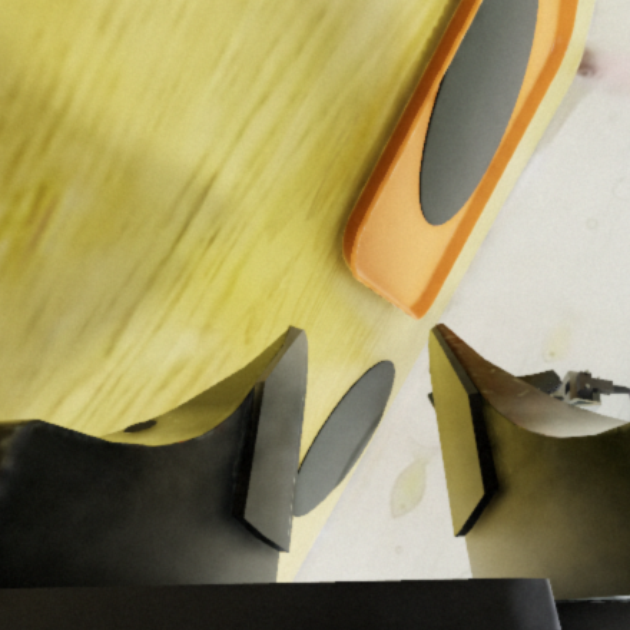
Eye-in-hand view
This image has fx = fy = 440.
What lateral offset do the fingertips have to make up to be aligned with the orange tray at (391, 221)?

right: 20 mm

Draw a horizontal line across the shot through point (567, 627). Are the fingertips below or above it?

above

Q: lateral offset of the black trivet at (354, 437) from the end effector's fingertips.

left: 11 mm

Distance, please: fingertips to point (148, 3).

101 mm

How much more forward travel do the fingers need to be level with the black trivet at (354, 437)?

82 mm

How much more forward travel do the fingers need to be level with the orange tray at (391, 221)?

140 mm

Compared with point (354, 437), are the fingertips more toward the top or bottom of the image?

top

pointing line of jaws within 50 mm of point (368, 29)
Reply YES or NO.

YES

